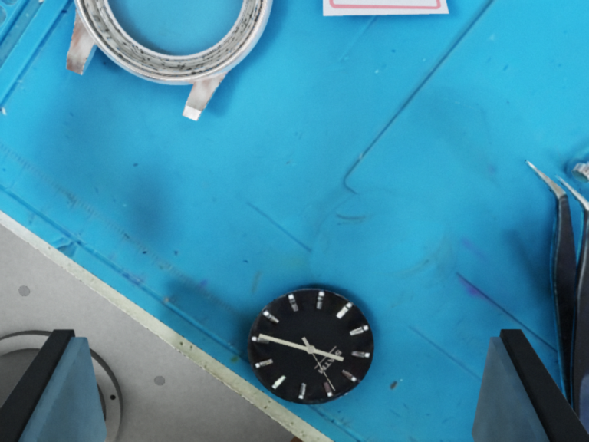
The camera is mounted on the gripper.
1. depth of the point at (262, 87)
roughly 14.6 cm
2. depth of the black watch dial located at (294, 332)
roughly 15.7 cm
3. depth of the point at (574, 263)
roughly 15.5 cm
